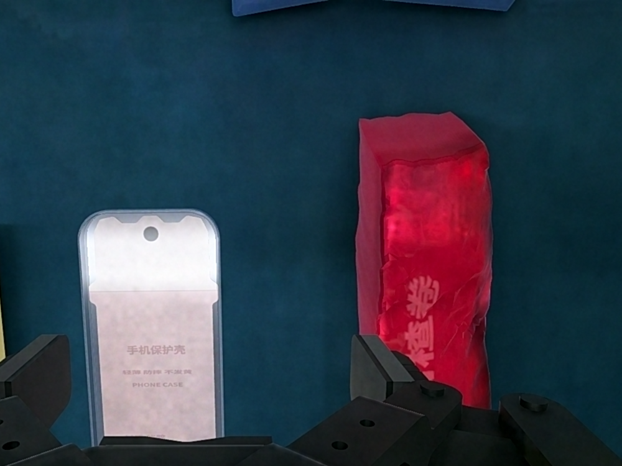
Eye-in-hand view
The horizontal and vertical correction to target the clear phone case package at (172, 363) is 26 mm left and 36 mm down.
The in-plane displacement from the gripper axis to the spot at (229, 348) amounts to 2 mm right and 32 mm down.
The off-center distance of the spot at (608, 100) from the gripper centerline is 182 mm right.
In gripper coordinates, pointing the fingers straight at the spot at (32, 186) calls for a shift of 94 mm left and 51 mm up.
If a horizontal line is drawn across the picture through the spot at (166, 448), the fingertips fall above it.
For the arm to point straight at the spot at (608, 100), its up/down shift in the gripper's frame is 92 mm up.
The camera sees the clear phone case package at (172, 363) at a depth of 249 mm.
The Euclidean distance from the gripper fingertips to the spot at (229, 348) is 102 mm.
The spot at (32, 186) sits 144 mm from the gripper's fingertips.
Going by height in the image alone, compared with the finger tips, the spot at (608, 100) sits higher.
